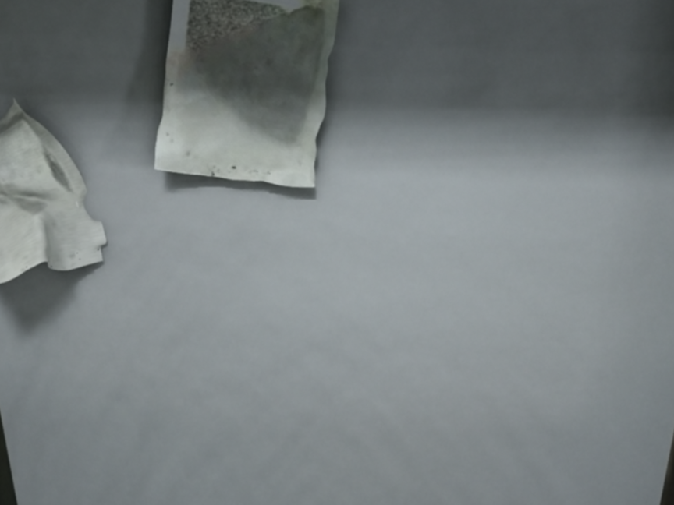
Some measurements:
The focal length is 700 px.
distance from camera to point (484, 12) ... 0.27 m.
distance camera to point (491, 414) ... 0.32 m.
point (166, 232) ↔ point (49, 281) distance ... 0.06 m.
